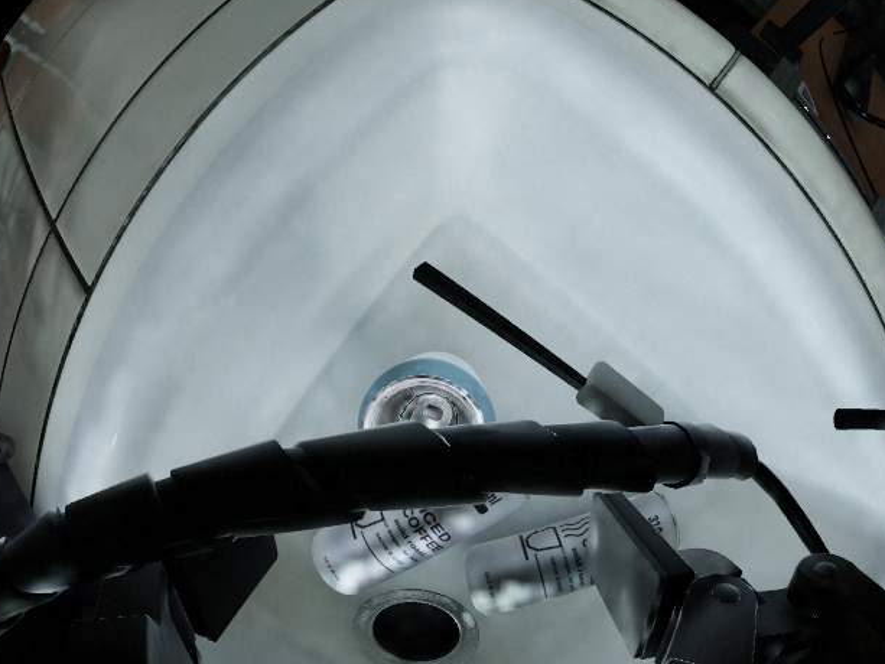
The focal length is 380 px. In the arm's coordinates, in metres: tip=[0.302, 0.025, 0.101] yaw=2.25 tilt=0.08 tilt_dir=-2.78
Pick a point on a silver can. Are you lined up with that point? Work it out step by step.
Silver can: pixel (519, 572)
Going straight down, the gripper lands at: (440, 452)
Gap right in the picture ~ 0.049 m
Gap up in the picture ~ -0.106 m
Picture right, in the arm's axes = (cos(yaw), sin(yaw)) = (cos(2.25), sin(2.25)) = (-0.628, 0.778)
Picture up, in the arm's axes = (-sin(yaw), cos(yaw)) = (-0.778, -0.628)
Move = gap right * picture right + gap up * picture up = 0.049 * (-0.628, 0.778) + (-0.106) * (-0.778, -0.628) = (0.052, 0.105) m
New position = tip + move = (0.302, 0.025) + (0.052, 0.105) = (0.354, 0.130) m
Distance to move = sqrt(0.052**2 + 0.105**2) = 0.117 m
Lined up (within 0.02 m)? 0.117 >= 0.02, so no
